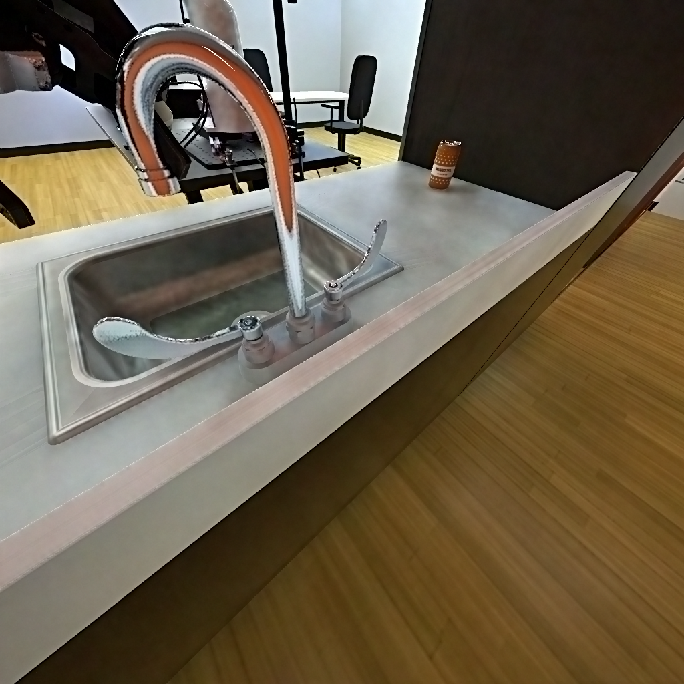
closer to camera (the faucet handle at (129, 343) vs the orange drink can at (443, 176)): the faucet handle
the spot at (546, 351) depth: 1465 mm
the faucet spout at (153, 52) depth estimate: 122 mm
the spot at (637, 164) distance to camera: 504 mm
